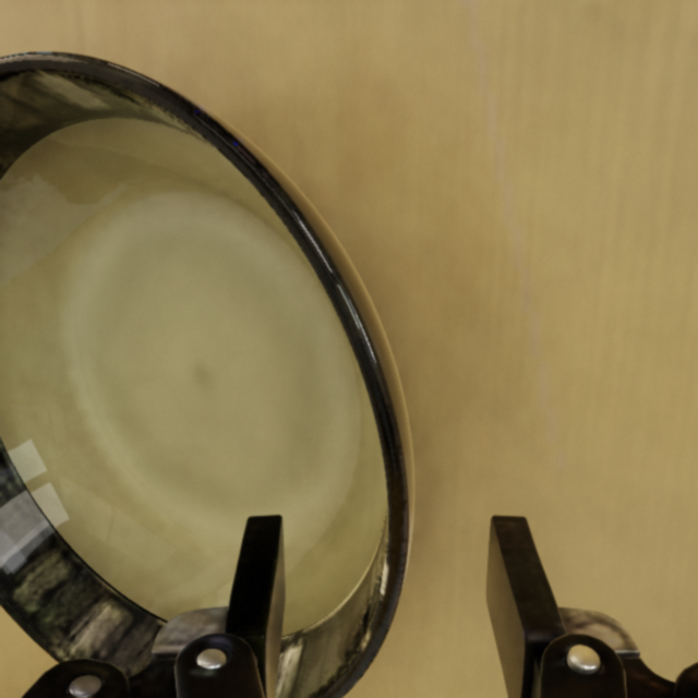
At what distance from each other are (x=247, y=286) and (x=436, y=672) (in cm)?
14.3

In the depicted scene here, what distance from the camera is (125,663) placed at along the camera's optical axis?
27.5 cm

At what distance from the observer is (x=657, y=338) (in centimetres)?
20.5

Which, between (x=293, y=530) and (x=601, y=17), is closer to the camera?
(x=601, y=17)

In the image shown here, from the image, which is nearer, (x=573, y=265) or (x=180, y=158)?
(x=573, y=265)

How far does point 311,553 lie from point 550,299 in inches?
4.37

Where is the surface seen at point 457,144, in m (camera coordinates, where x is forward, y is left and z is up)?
(0.216, -0.028, 0.054)

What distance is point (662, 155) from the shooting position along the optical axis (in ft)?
0.627

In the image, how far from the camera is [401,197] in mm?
228

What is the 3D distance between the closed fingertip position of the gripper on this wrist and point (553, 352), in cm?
7.8

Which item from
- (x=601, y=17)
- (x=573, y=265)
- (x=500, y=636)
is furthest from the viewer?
(x=573, y=265)

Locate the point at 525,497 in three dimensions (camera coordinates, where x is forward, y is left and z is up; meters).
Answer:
(0.237, -0.051, -0.043)

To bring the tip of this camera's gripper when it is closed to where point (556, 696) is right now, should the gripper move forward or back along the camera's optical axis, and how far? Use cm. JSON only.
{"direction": "back", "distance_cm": 5.4}

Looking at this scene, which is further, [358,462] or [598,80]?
[358,462]

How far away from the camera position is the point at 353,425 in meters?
0.241

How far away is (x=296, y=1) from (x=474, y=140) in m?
0.064

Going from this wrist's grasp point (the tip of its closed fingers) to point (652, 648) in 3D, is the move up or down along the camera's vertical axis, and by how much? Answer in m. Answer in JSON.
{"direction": "down", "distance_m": 0.042}

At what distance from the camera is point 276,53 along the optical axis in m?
0.235

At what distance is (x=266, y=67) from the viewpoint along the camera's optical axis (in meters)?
0.238

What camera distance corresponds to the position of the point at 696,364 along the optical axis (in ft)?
0.662

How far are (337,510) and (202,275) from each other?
0.084 meters

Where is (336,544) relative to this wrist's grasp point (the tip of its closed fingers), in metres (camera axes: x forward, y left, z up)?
(0.078, 0.011, -0.017)

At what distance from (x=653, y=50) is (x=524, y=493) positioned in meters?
0.122

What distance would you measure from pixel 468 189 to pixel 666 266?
54 millimetres

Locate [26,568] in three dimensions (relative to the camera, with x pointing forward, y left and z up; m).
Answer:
(0.291, 0.114, -0.078)

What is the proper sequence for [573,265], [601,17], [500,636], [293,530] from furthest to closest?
[293,530] > [573,265] > [601,17] > [500,636]

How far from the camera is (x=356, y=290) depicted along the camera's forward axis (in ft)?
0.587
